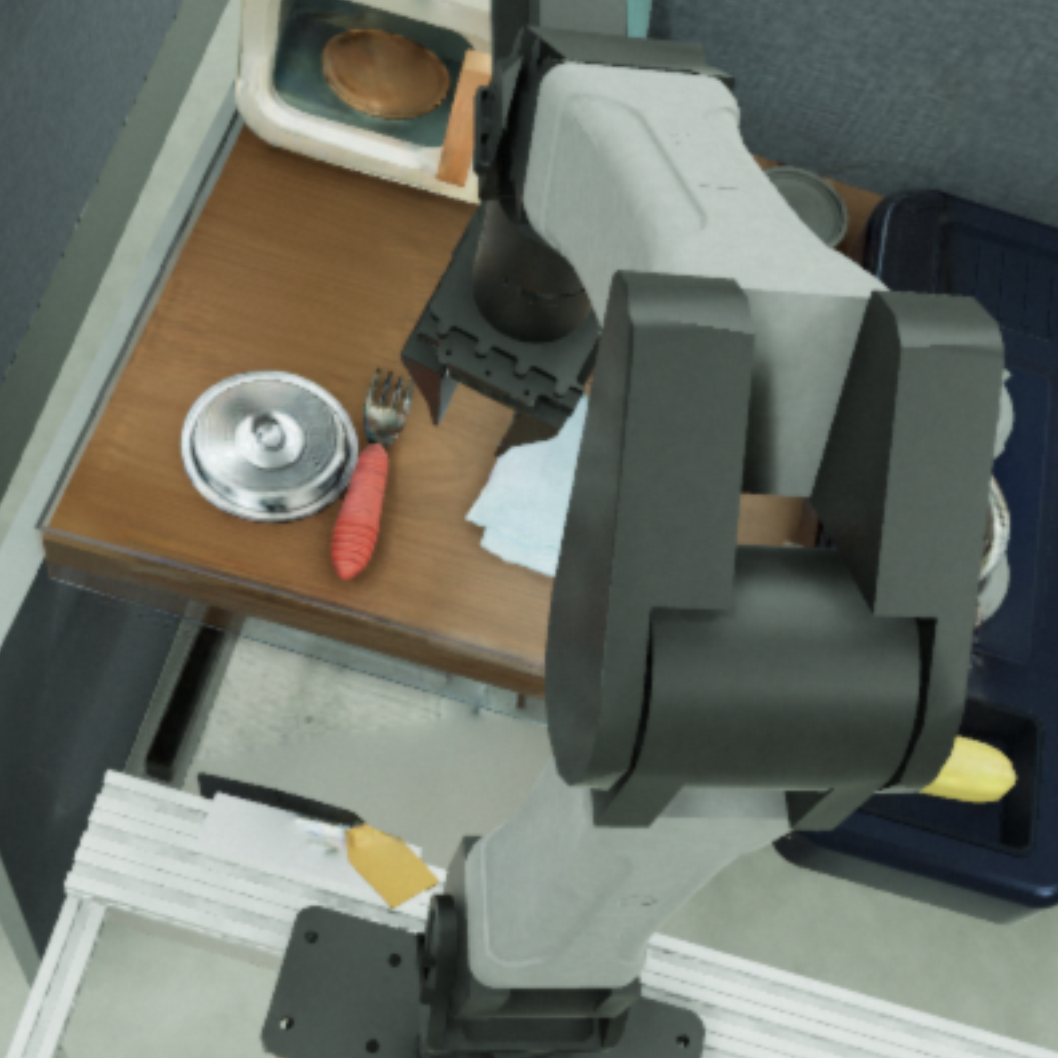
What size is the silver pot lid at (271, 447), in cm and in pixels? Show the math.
Actual size ≈ 9.6 cm
Opposite edges: (182, 447), (358, 447)
Size in pixels = 358 - 182 = 176 px
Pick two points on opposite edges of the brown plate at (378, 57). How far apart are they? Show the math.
Actual size ≈ 7.9 cm
Opposite edges: (320, 54), (446, 96)
Size in pixels = √((446 - 320)² + (96 - 54)²) = 133 px
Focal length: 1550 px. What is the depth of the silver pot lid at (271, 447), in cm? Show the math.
Depth = focal length · actual size / size in pixels = 1550 · 9.6 / 176 = 84.5 cm
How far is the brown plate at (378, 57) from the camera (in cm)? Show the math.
Depth = focal length · actual size / size in pixels = 1550 · 7.9 / 133 = 92.1 cm
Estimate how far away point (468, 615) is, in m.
0.83
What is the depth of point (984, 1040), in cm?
77.4
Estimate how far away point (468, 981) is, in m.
0.58
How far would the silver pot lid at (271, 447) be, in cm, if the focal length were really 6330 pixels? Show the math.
Depth = focal length · actual size / size in pixels = 6330 · 9.6 / 176 = 345.3 cm
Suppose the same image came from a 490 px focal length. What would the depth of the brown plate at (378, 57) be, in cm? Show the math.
Depth = focal length · actual size / size in pixels = 490 · 7.9 / 133 = 29.1 cm
